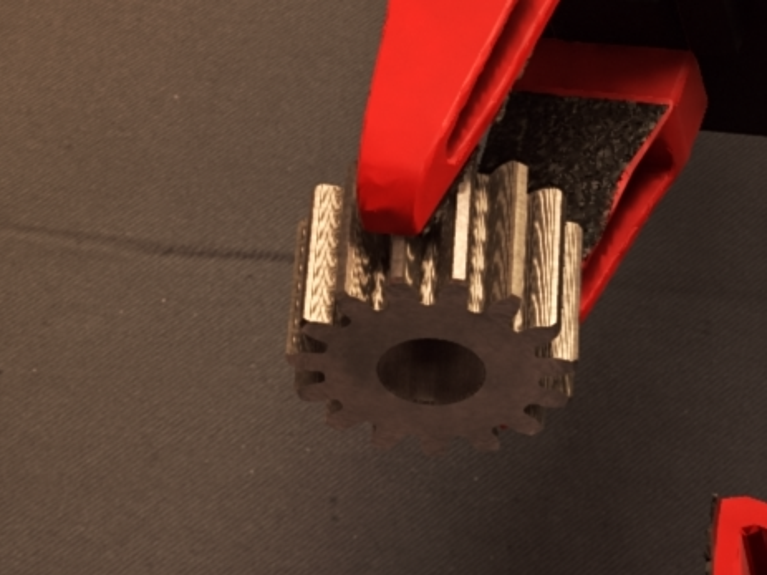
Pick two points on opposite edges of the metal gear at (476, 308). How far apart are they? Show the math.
Physical size ≈ 4.2 cm
Endpoints: (291, 301), (579, 312)
Size in the image = √((579 - 291)² + (312 - 301)²) = 288 px
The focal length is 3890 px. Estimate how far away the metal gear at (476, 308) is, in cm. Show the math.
Depth = focal length · physical size / size in the image = 3890 · 4.2 / 288 = 56.7 cm
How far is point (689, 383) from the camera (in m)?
0.816
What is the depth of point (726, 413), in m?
0.808
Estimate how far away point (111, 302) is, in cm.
84.6
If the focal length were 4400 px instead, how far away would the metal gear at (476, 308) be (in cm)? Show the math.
Depth = focal length · physical size / size in the image = 4400 · 4.2 / 288 = 64.2 cm
